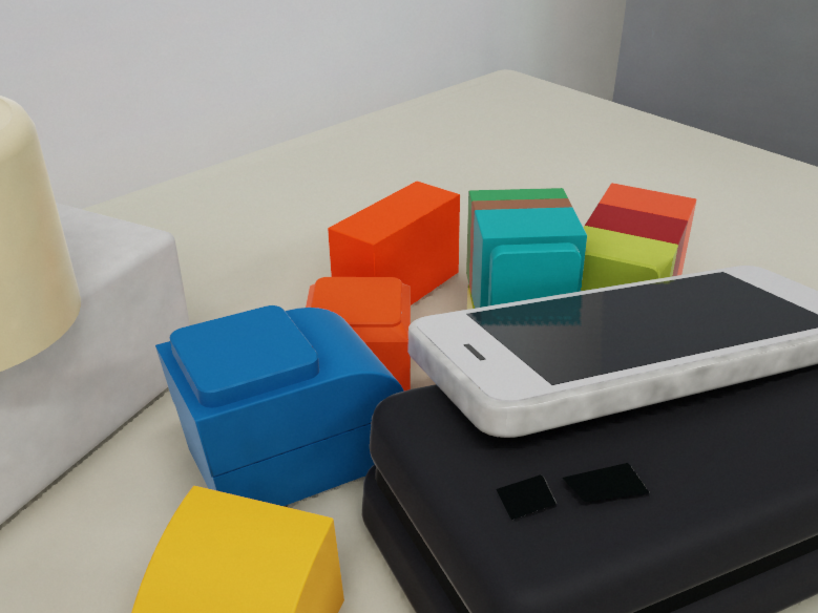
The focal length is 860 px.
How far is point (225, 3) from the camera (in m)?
0.387
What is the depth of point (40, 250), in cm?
18.8
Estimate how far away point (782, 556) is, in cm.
19.1
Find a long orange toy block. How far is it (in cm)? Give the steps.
Position in the image: (383, 231)
Edges: (377, 201), (426, 293)
Apparent size = √((426 - 377)² + (293 - 201)²) = 104 px
Physical size ≈ 3.6 cm
Depth = focal length · physical size / apparent size = 860 · 3.6 / 104 = 29.8 cm
